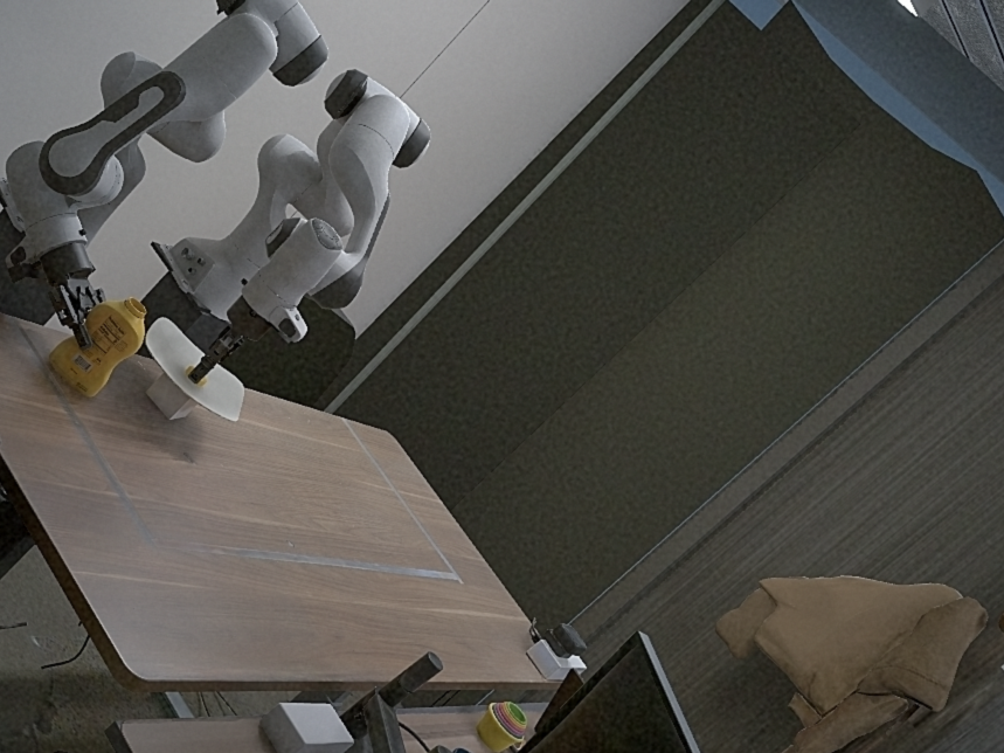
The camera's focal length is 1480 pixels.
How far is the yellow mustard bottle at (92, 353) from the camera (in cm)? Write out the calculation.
True size ≈ 17.4 cm
Endpoints: (65, 381), (141, 303)
Apparent size = sqrt((141 - 65)^2 + (381 - 303)^2) = 109 px
Depth = focal length * true size / apparent size = 1480 * 17.4 / 109 = 236.3 cm
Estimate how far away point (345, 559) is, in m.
2.695
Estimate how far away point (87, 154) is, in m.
2.261
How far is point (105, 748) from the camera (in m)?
3.314
